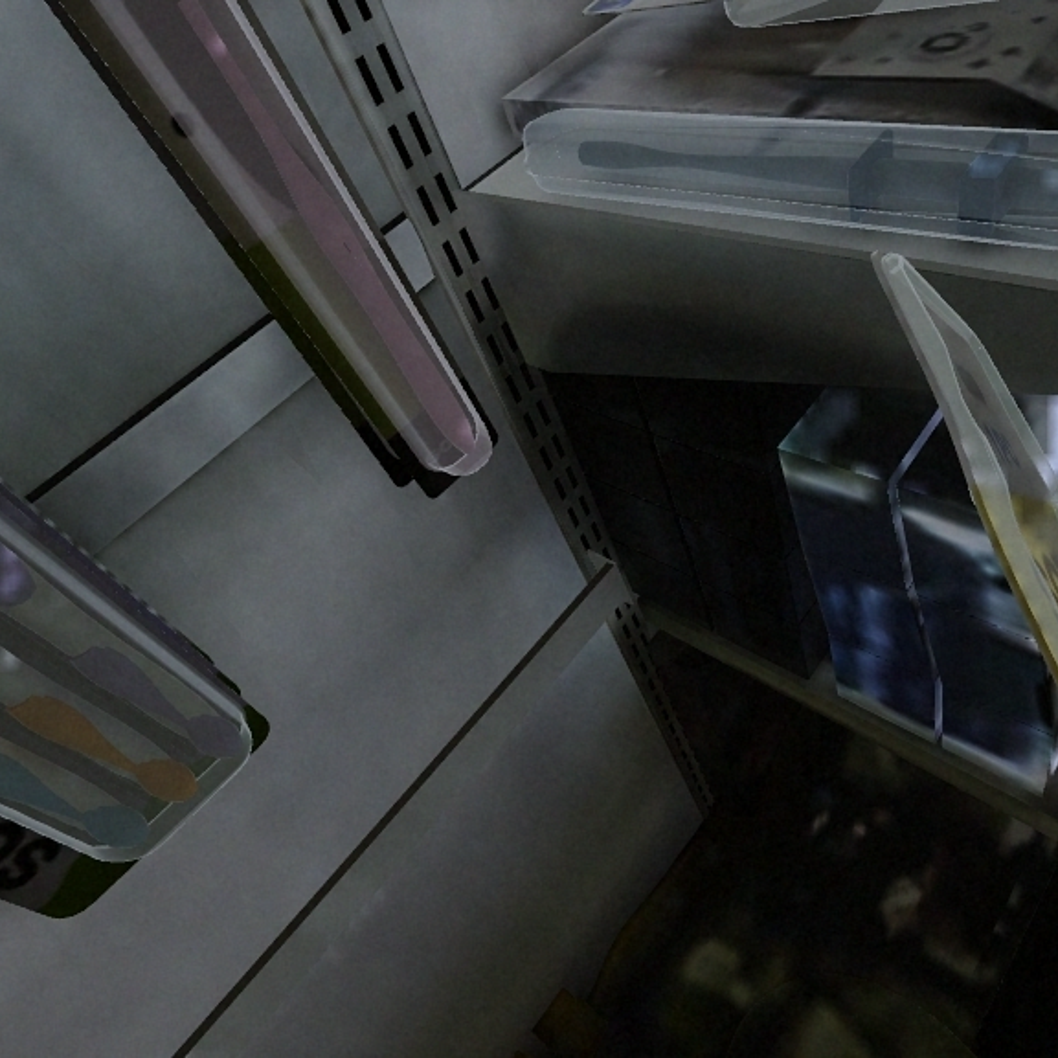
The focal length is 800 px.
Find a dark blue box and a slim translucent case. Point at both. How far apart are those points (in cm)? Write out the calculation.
Dark blue box: pixel (897, 687), depth: about 40.8 cm
Slim translucent case: pixel (985, 180), depth: about 19.7 cm
Gap in the image plane: about 17.5 cm
Depth gap = 40.8 - 19.7 = 21.1 cm
Total distance = sqrt(gap in the image plane^2 + depth gap^2) = sqrt(17.5^2 + 21.1^2) = 27.4 cm
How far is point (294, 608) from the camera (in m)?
0.354
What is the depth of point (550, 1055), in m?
0.723
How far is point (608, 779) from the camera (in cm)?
62.5
